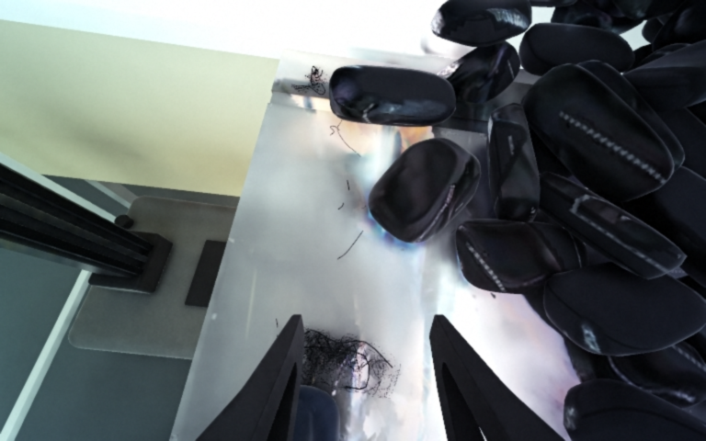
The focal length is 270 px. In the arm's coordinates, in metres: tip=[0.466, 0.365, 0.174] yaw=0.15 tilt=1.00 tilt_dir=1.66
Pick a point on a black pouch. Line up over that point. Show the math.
Black pouch: at (620, 168)
Going straight down, the gripper lands at: (342, 329)
Error right in the picture ~ 0.231 m
Error up in the picture ~ 0.127 m
Picture right, in the arm's axes = (cos(yaw), sin(yaw)) = (cos(0.15), sin(0.15)) = (0.989, 0.149)
Picture up, in the arm's axes = (-sin(yaw), cos(yaw)) = (-0.149, 0.989)
Move = error right * picture right + error up * picture up = 0.231 * (0.989, 0.149) + 0.127 * (-0.149, 0.989) = (0.210, 0.160) m
Target = tip + move = (0.466, 0.365) + (0.210, 0.160) = (0.676, 0.525) m
Length of the move = sqrt(0.210**2 + 0.160**2) = 0.264 m
Lined up before the move (within 0.02 m)? 0.264 >= 0.02, so no
